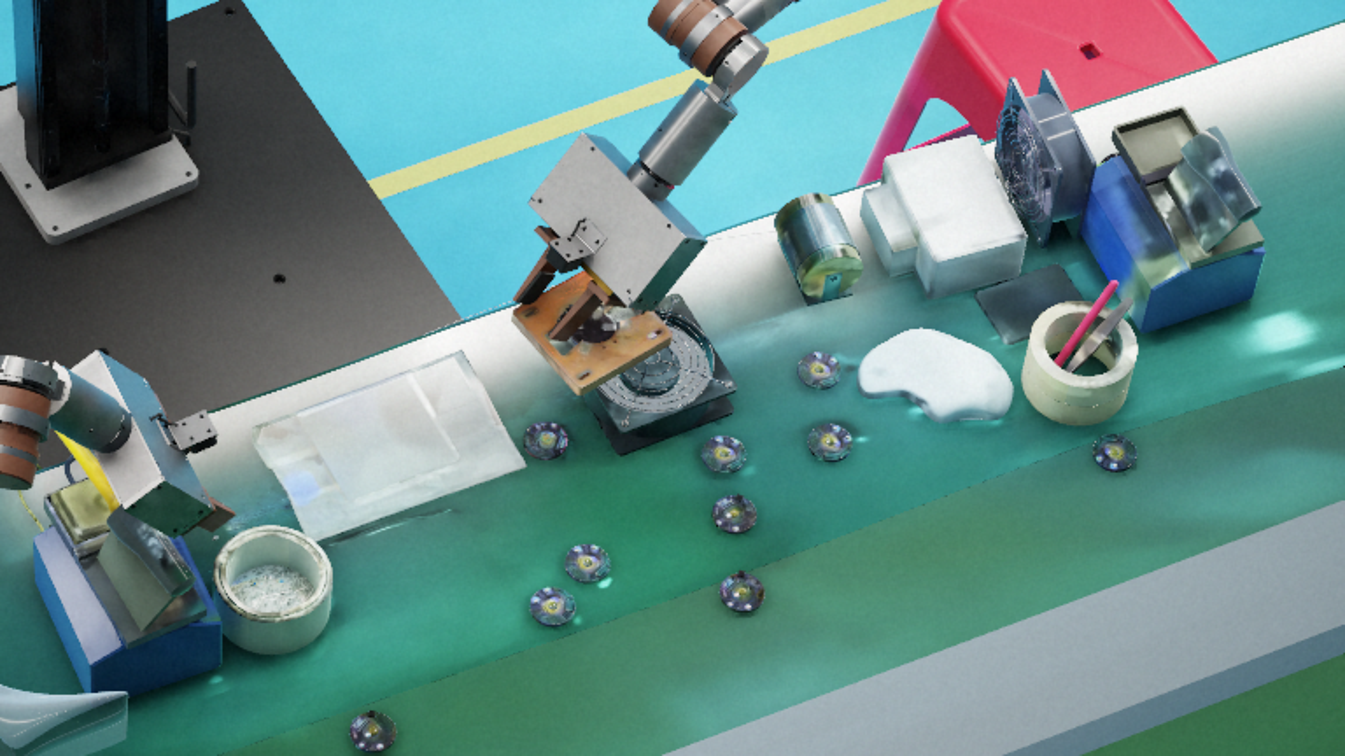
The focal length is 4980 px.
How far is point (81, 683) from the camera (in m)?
4.307
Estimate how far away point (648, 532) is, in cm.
445.1
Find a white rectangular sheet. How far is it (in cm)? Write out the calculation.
Position in the image: (396, 433)
Edge pixels: (282, 486), (493, 408)
Apparent span = √((493 - 282)² + (486 - 408)²) = 225 px
Physical span ≈ 20.9 cm
Distance from the camera = focal length × physical span / apparent span = 4980 × 20.9 / 225 = 462.6 cm
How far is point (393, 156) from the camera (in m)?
5.507
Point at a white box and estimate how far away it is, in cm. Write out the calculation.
Position in the image: (969, 223)
Edge pixels: (922, 147), (961, 292)
Apparent span = √((961 - 922)² + (292 - 147)²) = 150 px
Physical span ≈ 14.2 cm
Distance from the camera = focal length × physical span / apparent span = 4980 × 14.2 / 150 = 471.4 cm
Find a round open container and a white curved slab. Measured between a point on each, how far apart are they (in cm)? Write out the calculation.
Round open container: pixel (289, 583), depth ≈ 437.8 cm
White curved slab: pixel (934, 375), depth ≈ 455.4 cm
Difference in the image plane ≈ 60.5 cm
Depth difference = 455.4 - 437.8 = 17.6 cm
Straight-line distance = √(difference in the image plane² + depth difference²) = √(60.5² + 17.6²) = 63.0 cm
